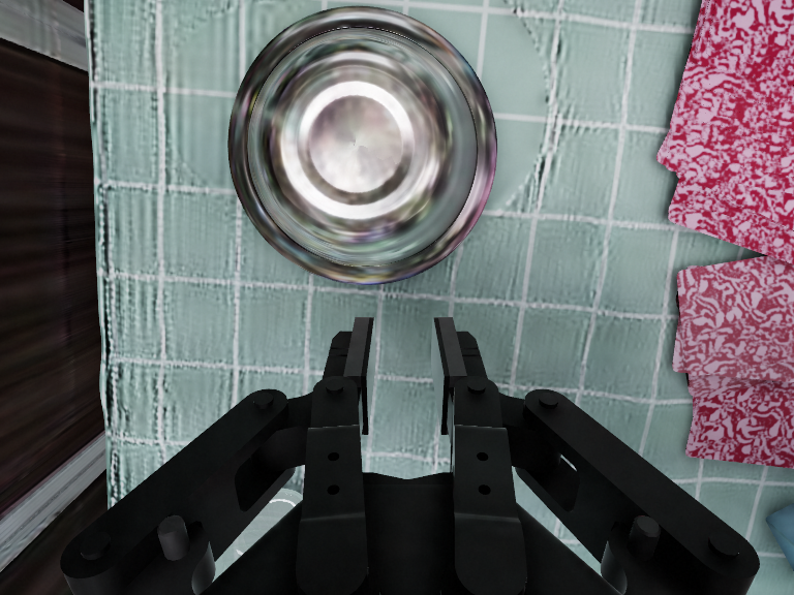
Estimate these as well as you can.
Left or right: where is the pink cards at (737, 340) relative to the jaws?
Answer: Should be right.
How far are the pincers' tips from point (540, 380)?
Answer: roughly 13.4 cm
How much more forward travel do the fingers need to be level with the pink cards at (737, 340)?
Answer: 8.0 cm forward.
what in-plane offset gets the end effector aligned with point (765, 530) in the wrist cam view
Answer: You'd go 21.7 cm to the right and 16.5 cm down.
What's the approach distance from the fingertips to point (188, 310)?
Answer: Roughly 9.1 cm.
Say whether the arm needs to shift left or right to align with point (188, 310).
Answer: Hmm, left.
Would moving the gripper 11 cm in its pointing direction leave it still before point (765, 530)? Write 1 for yes and 0 for no.
Answer: 0
